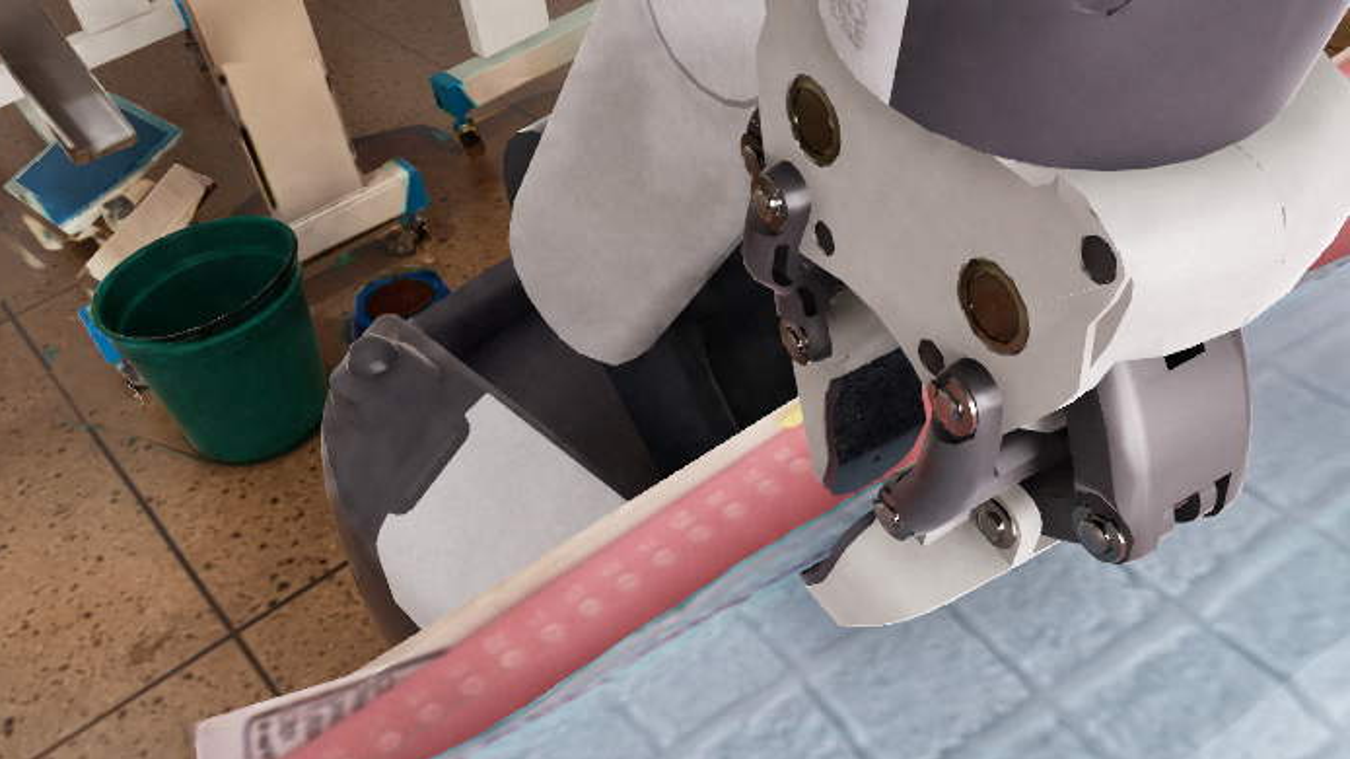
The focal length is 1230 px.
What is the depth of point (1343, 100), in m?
0.136
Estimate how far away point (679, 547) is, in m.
0.272
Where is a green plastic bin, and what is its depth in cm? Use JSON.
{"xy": [209, 366], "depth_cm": 137.9}
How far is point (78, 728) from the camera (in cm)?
125.2
